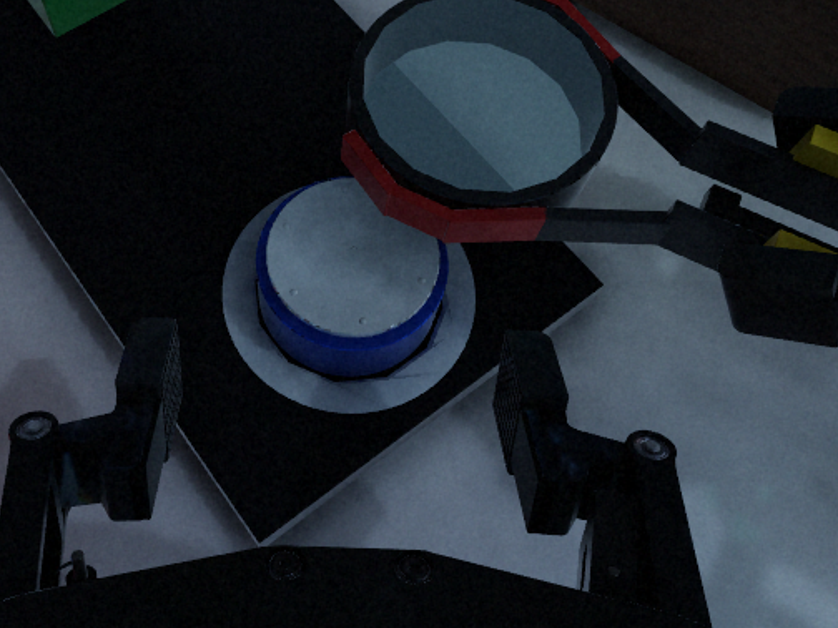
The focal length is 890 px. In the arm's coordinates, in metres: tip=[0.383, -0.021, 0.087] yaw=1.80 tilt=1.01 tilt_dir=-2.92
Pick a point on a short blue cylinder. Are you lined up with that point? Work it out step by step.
Short blue cylinder: pixel (323, 253)
Where the gripper would land if lowered vertically: (330, 435)
Offset right in the picture ≈ -0.003 m
Offset up in the picture ≈ 0.036 m
Picture right, in the arm's axes = (cos(yaw), sin(yaw)) = (cos(1.80), sin(1.80)) = (-0.227, 0.974)
Picture up, in the arm's axes = (-sin(yaw), cos(yaw)) = (-0.974, -0.227)
Move = offset right × picture right + offset up × picture up = -0.003 × (-0.227, 0.974) + 0.036 × (-0.974, -0.227) = (-0.034, -0.011) m
Goal = tip + move = (0.383, -0.021) + (-0.034, -0.011) = (0.349, -0.032) m
Length of the move = √((-0.034)² + (-0.011)²) = 0.036 m
Lined up (within 0.02 m)? 0.036 ≥ 0.02, so no
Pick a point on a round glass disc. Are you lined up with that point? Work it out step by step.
Round glass disc: pixel (492, 53)
Where the gripper would land if lowered vertically: (330, 435)
Offset right in the picture ≈ 0.030 m
Offset up in the picture ≈ 0.067 m
Picture right, in the arm's axes = (cos(yaw), sin(yaw)) = (cos(1.80), sin(1.80)) = (-0.227, 0.974)
Picture up, in the arm's axes = (-sin(yaw), cos(yaw)) = (-0.974, -0.227)
Move = offset right × picture right + offset up × picture up = 0.030 × (-0.227, 0.974) + 0.067 × (-0.974, -0.227) = (-0.072, 0.014) m
Goal = tip + move = (0.383, -0.021) + (-0.072, 0.014) = (0.311, -0.007) m
Length of the move = √((-0.072)² + 0.014²) = 0.073 m
Lined up (within 0.02 m)? 0.073 ≥ 0.02, so no
